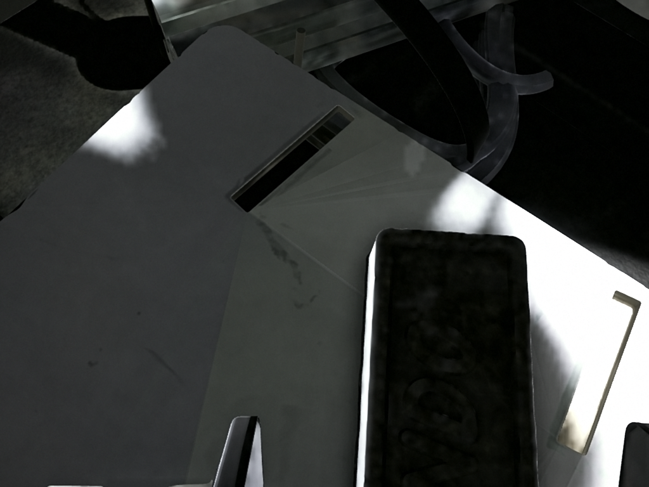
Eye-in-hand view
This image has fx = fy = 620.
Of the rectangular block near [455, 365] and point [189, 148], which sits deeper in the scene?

point [189, 148]

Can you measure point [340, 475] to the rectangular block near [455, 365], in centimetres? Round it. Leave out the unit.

5

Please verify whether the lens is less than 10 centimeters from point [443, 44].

no

